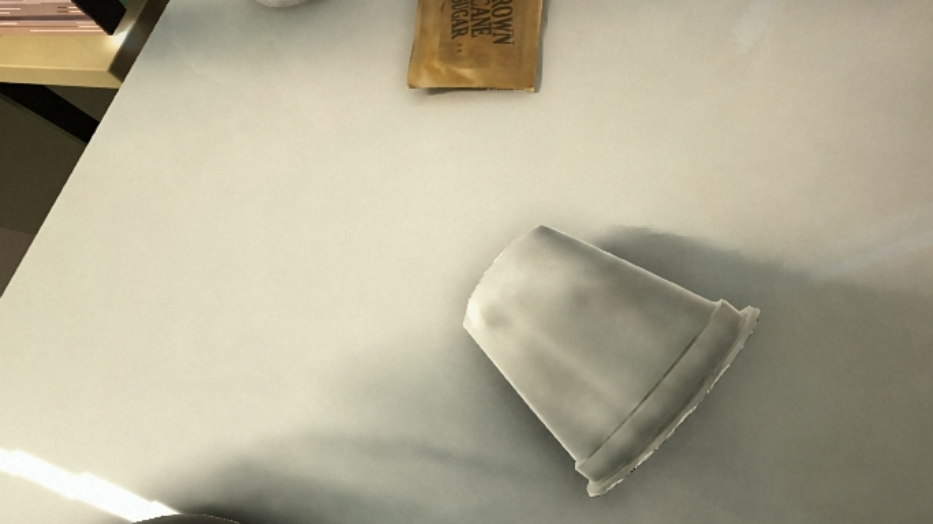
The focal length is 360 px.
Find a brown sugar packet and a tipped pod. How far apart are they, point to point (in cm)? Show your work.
Brown sugar packet: at (466, 17), depth ≈ 14.4 cm
Tipped pod: at (629, 344), depth ≈ 6.3 cm
Offset in the image plane ≈ 11.9 cm
Depth offset = 14.4 - 6.3 = 8.1 cm
Straight-line distance = √(offset in the image plane² + depth offset²) = √(11.9² + 8.1²) = 14.4 cm
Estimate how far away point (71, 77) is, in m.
0.401
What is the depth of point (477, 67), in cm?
13.7
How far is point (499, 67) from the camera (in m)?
0.136
